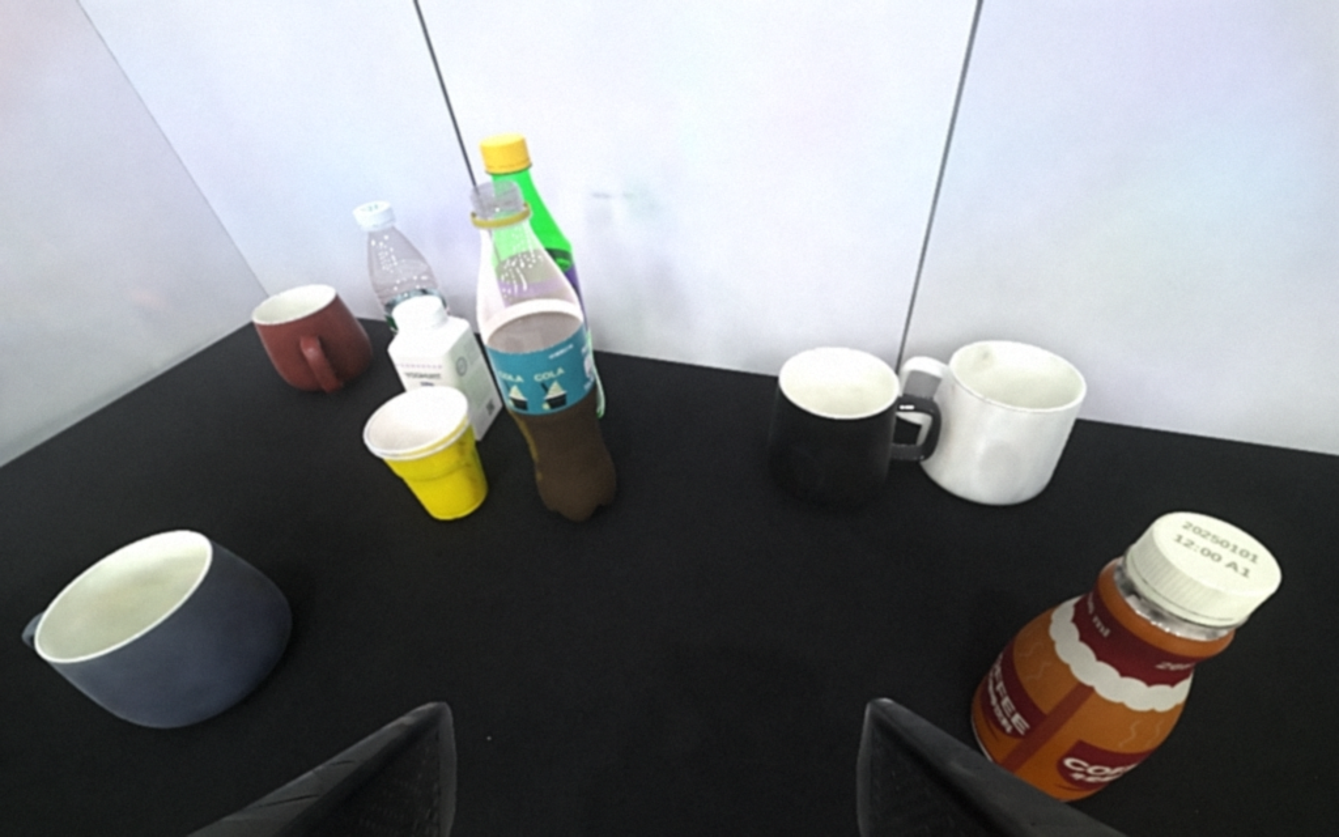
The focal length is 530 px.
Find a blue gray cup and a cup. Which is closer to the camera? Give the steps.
Blue gray cup: at (132, 616), depth ≈ 33.5 cm
Cup: at (845, 404), depth ≈ 44.2 cm
Compare the depths: 33.5 < 44.2
Closer: blue gray cup
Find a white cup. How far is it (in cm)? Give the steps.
Location: (985, 427)
Opposite edges: (948, 491), (1008, 341)
Apparent size = sqrt((1008 - 948)^2 + (491 - 341)^2) = 162 px
Real size ≈ 12.1 cm
Depth = focal length * real size / apparent size = 530 * 12.1 / 162 = 39.6 cm
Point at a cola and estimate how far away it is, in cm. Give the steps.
Location: (559, 383)
Opposite edges: (484, 183), (593, 509)
Apparent size = sqrt((593 - 484)^2 + (509 - 183)^2) = 344 px
Real size ≈ 22.7 cm
Depth = focal length * real size / apparent size = 530 * 22.7 / 344 = 35.0 cm
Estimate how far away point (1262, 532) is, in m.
0.36
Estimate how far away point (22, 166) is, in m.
0.52
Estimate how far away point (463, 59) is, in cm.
44.0
